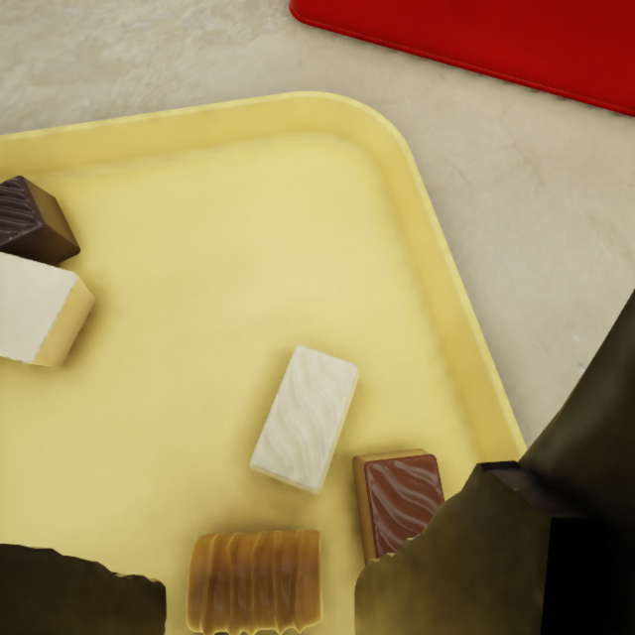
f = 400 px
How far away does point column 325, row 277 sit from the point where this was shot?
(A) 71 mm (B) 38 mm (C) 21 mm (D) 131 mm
D
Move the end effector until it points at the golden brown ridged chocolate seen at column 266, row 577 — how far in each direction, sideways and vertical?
1 mm right, then 11 mm down
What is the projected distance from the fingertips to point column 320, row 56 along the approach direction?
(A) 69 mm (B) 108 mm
B
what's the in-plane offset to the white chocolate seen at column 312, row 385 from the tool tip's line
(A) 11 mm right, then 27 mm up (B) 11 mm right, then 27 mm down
A
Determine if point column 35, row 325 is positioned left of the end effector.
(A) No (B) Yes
B
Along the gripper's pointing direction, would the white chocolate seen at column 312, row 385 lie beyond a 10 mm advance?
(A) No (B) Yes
B
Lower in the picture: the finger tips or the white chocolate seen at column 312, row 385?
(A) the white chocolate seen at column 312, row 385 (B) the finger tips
B
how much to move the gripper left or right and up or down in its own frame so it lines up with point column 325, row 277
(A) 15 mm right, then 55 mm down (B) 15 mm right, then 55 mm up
B
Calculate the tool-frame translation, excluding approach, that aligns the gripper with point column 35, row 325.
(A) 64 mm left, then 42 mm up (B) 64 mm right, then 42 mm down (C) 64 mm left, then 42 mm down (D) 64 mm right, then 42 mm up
A
